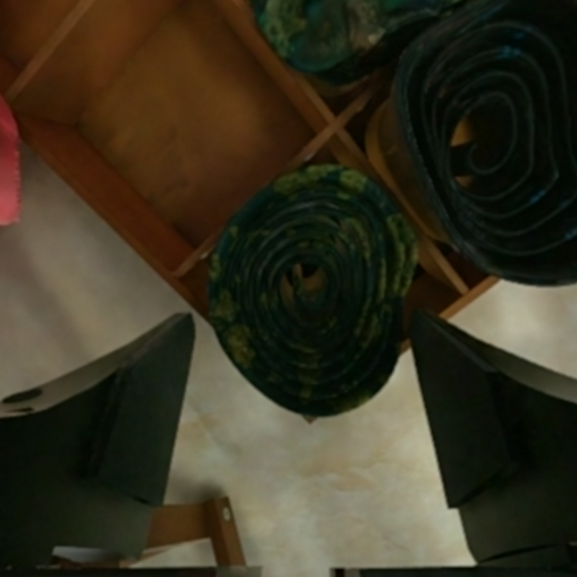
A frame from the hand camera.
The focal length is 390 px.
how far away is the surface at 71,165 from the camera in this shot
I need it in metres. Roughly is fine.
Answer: Approximately 0.15 metres.
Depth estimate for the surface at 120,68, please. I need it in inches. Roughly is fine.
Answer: Maybe 7 inches.
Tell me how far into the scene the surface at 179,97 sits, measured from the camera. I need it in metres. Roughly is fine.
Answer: Maybe 0.18 metres.
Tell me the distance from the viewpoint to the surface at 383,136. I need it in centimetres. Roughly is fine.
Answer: Estimated at 15 centimetres.
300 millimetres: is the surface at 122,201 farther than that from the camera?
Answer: no
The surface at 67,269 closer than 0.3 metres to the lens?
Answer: yes
